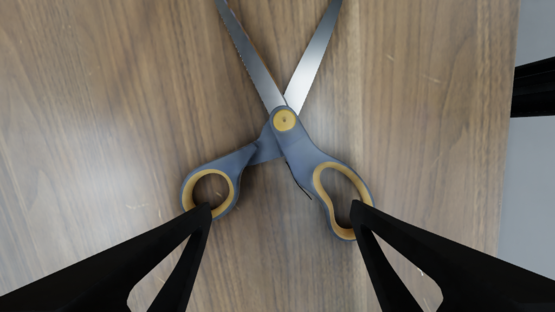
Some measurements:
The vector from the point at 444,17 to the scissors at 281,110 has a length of 12.9 centimetres.
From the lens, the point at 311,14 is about 12.3 centimetres away.
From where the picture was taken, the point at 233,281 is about 15.6 centimetres away.
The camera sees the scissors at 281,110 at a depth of 12.0 centimetres.
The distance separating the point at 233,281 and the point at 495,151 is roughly 23.4 centimetres.
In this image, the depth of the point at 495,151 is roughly 13.4 centimetres.
